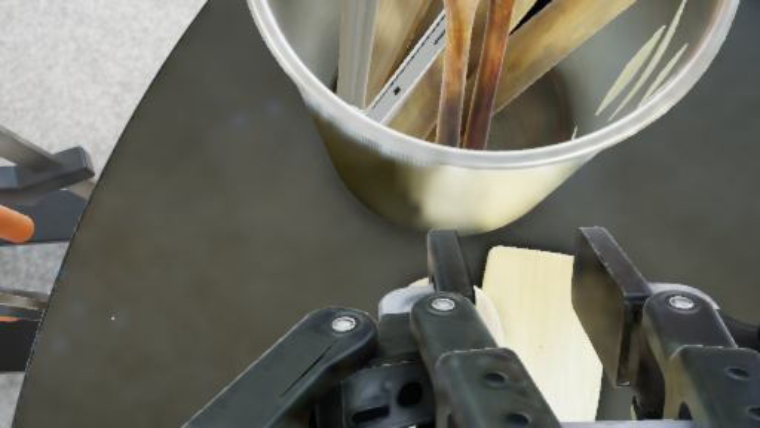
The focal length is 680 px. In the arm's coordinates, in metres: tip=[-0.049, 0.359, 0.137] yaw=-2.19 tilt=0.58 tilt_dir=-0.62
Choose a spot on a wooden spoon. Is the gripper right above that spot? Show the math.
Wooden spoon: pixel (498, 26)
Spot straight below the gripper: (458, 312)
Error right in the picture: about 0.004 m
Error up in the picture: about 0.080 m
Picture right, in the arm's axes = (cos(yaw), sin(yaw)) = (cos(-2.19), sin(-2.19)) = (-0.580, -0.814)
Picture up, in the arm's axes = (-sin(yaw), cos(yaw)) = (0.814, -0.580)
Move = error right * picture right + error up * picture up = 0.004 * (-0.580, -0.814) + 0.080 * (0.814, -0.580) = (0.063, -0.050) m
Goal = tip + move = (-0.049, 0.359) + (0.063, -0.050) = (0.014, 0.309) m
Distance to move = sqrt(0.063^2 + (-0.050)^2) = 0.080 m
Lined up (within 0.02 m)? 0.080 >= 0.02, so no
